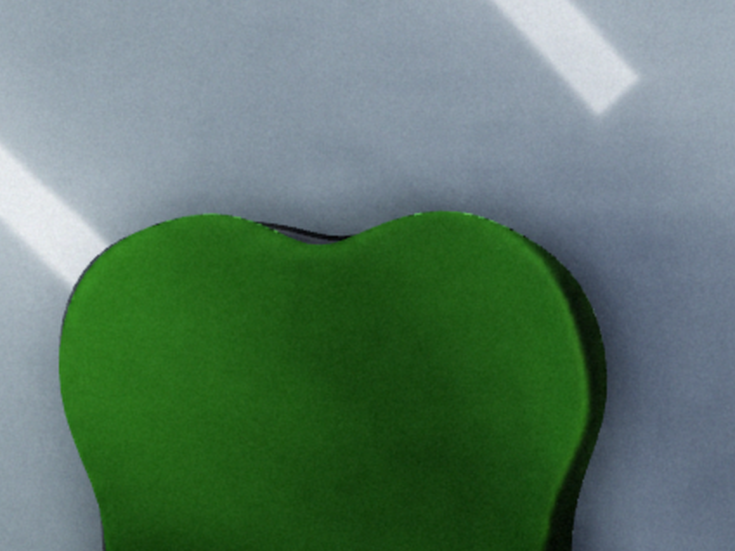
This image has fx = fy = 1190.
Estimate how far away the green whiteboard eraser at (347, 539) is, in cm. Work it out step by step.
Actual size ≈ 3.5 cm
Endpoints: (102, 539), (571, 539)
Size in the image = 571 − 102 = 469 px
Distance from the camera = focal length × actual size ÷ size in the image = 1190 × 3.5 ÷ 469 = 8.9 cm
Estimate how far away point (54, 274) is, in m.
0.102
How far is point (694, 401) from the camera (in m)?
0.102
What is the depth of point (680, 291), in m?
0.101
